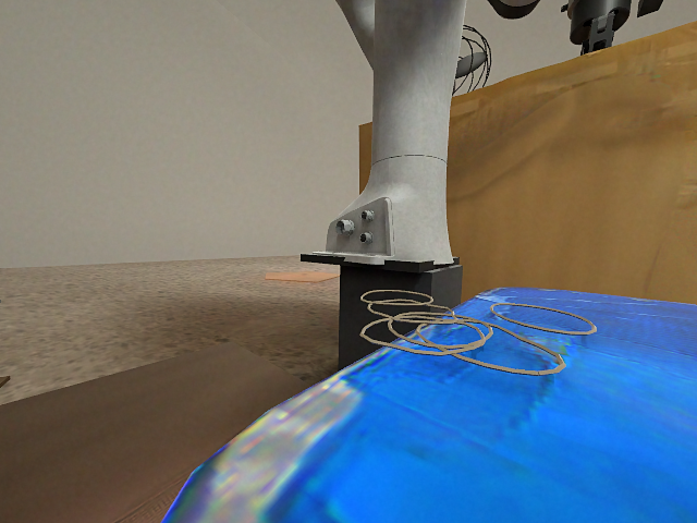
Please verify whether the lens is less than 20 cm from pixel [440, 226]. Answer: No
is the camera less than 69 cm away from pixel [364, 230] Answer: Yes
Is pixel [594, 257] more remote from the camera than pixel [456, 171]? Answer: No
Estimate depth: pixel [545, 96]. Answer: 39 cm
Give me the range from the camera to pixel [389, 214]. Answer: 31 cm
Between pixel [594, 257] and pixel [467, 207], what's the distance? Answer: 19 cm
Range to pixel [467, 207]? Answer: 46 cm
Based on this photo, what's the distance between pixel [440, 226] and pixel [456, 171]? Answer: 20 cm
